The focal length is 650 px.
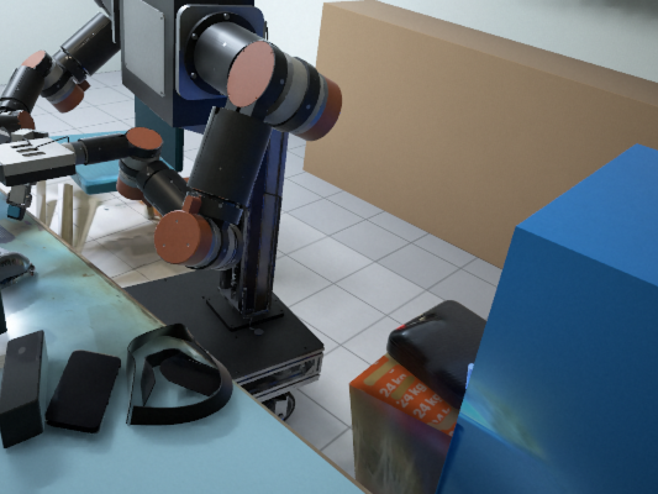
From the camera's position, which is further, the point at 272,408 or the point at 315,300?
the point at 315,300

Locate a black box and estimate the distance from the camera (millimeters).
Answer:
(12,434), 852 millimeters

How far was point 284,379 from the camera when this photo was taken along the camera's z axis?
75.21 inches

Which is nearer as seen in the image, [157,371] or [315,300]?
[157,371]

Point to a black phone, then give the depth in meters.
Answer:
(80, 383), 0.945 meters

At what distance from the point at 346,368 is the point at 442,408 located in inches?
30.91

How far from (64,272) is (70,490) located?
0.50 metres

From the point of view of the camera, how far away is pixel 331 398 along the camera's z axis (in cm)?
225.0

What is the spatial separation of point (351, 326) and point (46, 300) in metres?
1.61

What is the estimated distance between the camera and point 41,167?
3.451 ft

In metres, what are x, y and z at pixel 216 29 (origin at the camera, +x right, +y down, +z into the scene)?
(-0.220, -0.426, 1.270)

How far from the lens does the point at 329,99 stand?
3.788 feet

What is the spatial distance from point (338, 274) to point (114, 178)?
105.7cm

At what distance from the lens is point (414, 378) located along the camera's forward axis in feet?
5.66

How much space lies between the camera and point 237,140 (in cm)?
106.1

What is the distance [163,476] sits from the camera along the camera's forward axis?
2.791ft

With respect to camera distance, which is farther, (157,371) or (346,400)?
(346,400)

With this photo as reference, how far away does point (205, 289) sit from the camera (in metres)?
2.07

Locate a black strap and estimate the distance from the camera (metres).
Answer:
(182, 369), 0.994 metres

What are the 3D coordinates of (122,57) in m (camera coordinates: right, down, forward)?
(-0.494, -0.454, 1.561)
